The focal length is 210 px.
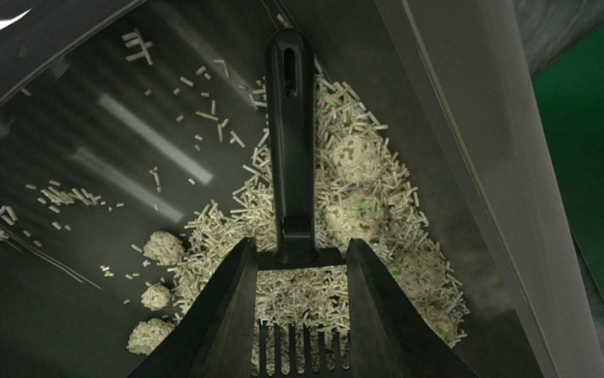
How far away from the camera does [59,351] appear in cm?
13.4

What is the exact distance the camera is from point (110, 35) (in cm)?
9.1

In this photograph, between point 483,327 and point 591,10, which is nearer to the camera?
point 591,10

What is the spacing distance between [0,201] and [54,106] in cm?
7.4

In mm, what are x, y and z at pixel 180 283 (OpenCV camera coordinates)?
(-90, 70, 152)

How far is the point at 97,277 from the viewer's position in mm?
147

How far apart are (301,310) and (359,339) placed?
0.360 ft

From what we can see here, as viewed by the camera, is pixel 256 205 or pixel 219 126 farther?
pixel 256 205

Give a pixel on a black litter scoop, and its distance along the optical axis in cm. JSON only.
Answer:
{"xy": [291, 114], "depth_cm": 9.2}

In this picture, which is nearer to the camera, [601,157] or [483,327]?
[601,157]

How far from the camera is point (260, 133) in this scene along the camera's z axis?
11.3cm

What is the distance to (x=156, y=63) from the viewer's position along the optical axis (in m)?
0.097

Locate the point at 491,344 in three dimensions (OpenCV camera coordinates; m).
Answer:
(0.136, 0.112, 0.147)

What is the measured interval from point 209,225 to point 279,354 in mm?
115

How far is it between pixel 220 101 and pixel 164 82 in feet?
0.088

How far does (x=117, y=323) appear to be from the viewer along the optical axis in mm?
159

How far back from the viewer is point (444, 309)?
15.8 centimetres

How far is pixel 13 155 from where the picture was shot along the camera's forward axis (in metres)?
0.109
